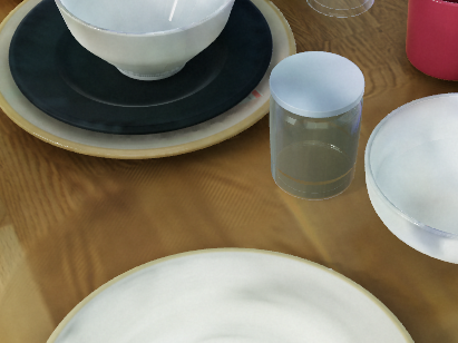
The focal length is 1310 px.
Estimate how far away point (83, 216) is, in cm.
98.7
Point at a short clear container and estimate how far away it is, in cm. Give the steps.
Position in the image: (296, 165)
Endpoints: (270, 146), (357, 150)
Size in the image = √((357 - 270)² + (150 - 146)²) = 87 px
True size ≈ 6.5 cm
Distance from the camera = focal length × true size / size in the image = 1310 × 6.5 / 87 = 97.9 cm
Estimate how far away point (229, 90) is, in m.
1.05
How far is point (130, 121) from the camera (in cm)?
102.5
